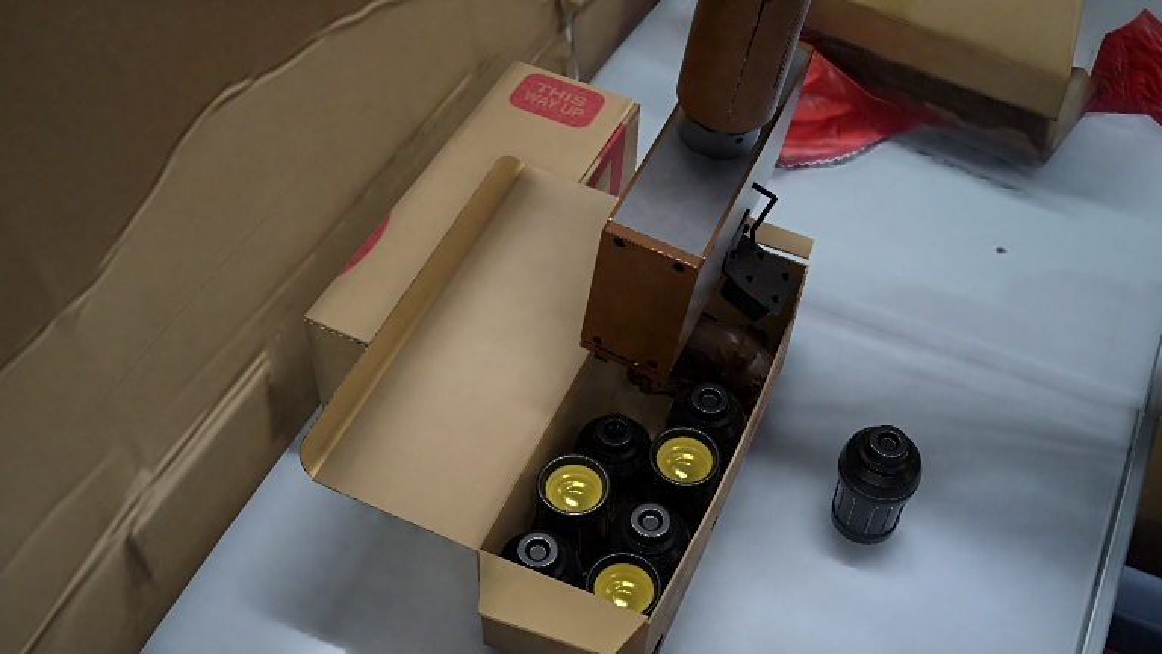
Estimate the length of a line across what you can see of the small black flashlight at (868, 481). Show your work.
Actual size ≈ 3.6 cm
Edge pixels: (838, 466), (907, 501)
Size in pixels = sqrt((907 - 838)^2 + (501 - 466)^2) = 77 px
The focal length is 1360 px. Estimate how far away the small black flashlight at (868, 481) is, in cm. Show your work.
Depth = focal length * actual size / size in pixels = 1360 * 3.6 / 77 = 63.6 cm
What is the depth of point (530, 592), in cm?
55.3
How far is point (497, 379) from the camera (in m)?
0.63
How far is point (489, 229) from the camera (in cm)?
69.0
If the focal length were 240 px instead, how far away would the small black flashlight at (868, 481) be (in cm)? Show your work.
Depth = focal length * actual size / size in pixels = 240 * 3.6 / 77 = 11.2 cm
